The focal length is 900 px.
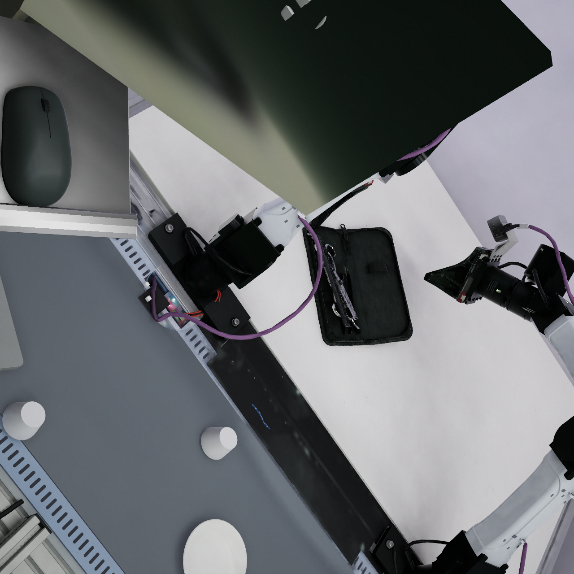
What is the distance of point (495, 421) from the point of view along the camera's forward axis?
1792 mm

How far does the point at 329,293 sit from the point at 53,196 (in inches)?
31.98

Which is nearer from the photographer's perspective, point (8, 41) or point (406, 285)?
point (8, 41)

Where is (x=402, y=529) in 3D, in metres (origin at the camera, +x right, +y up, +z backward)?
(0.194, -0.406, -1.504)

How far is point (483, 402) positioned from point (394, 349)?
10.21 inches

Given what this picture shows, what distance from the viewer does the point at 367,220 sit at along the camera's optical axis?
1735 millimetres

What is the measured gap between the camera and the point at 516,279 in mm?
1556

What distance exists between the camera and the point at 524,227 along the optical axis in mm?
1509

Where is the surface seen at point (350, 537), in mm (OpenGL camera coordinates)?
(100, -394, -1416)

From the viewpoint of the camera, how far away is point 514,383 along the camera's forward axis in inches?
74.23

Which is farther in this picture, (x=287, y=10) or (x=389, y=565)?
(x=389, y=565)

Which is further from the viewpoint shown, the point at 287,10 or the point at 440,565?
the point at 440,565

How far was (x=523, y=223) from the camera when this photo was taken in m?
1.514

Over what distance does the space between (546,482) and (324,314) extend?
1.491 feet

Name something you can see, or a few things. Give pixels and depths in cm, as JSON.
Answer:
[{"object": "computer mouse", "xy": [32, 112], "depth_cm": 79.6}, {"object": "white cup", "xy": [215, 441], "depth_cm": 127.1}]

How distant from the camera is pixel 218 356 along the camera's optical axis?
1363mm

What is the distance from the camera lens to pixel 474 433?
68.12 inches

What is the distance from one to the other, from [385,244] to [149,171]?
49.8cm
